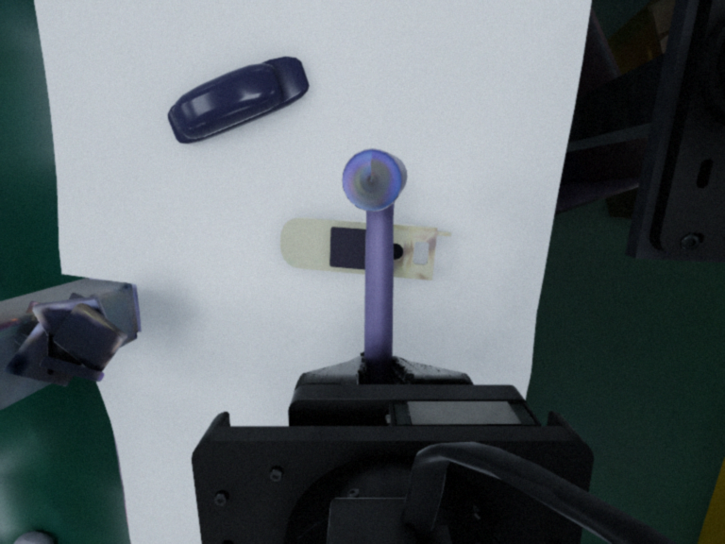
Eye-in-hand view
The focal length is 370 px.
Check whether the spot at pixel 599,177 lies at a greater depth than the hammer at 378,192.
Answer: yes
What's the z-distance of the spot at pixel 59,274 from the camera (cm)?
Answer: 29.9 cm
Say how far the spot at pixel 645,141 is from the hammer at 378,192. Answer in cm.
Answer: 58.1 cm
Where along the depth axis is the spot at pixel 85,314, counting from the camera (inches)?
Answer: 7.5 in
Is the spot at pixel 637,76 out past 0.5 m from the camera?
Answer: no
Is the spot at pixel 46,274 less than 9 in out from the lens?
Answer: no
